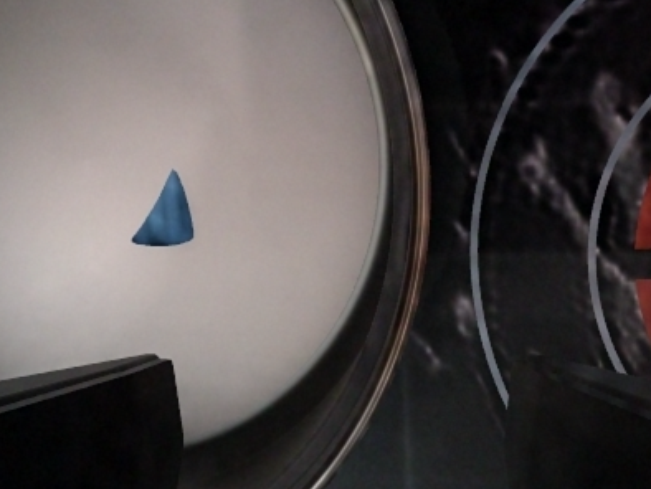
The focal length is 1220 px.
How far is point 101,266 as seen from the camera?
162 millimetres

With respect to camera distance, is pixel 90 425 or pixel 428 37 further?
pixel 428 37

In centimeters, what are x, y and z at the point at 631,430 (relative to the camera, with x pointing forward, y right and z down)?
(6.4, 1.6, 1.0)

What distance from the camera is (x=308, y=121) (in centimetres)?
15.3

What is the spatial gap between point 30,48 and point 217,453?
58 millimetres

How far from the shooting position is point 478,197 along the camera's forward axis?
155 mm

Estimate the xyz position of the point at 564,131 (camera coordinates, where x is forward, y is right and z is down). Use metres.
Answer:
(0.151, 0.030, -0.014)

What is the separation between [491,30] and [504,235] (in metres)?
0.026

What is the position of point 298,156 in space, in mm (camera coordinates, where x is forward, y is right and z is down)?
(154, -3, -11)

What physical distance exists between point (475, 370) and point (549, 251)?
0.061ft

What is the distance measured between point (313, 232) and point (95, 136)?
3.1cm

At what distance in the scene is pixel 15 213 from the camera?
16.4cm

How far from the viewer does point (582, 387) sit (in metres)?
0.079

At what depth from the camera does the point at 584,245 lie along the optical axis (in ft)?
0.501

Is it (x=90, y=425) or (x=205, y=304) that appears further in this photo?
(x=205, y=304)

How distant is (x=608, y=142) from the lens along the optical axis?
15.0 cm

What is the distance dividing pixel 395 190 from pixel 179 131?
0.042 metres

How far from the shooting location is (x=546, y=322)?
0.509 feet

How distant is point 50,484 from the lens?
0.242 ft

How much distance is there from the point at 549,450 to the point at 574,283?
6.8 centimetres
